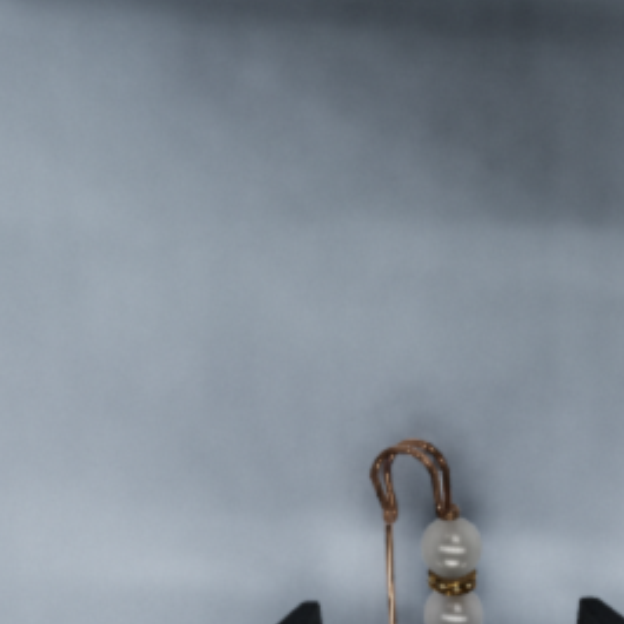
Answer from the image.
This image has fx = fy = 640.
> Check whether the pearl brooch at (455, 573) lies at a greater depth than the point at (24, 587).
nope
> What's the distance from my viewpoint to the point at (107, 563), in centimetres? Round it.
12
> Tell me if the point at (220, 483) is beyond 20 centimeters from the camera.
nope
